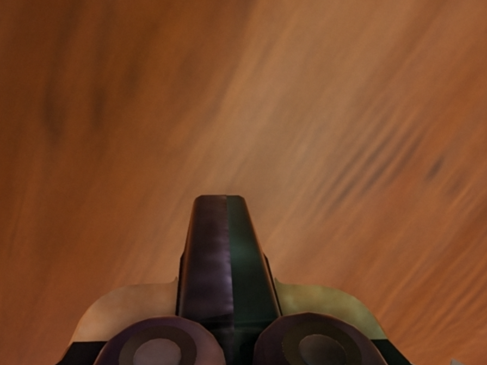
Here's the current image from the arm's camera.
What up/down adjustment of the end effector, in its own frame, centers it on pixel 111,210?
down 0.012m
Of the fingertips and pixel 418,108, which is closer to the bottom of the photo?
the fingertips
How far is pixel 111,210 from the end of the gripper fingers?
~0.055m
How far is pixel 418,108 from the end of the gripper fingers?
~0.077m
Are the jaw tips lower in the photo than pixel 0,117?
yes
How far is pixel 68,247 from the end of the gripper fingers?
~0.070m
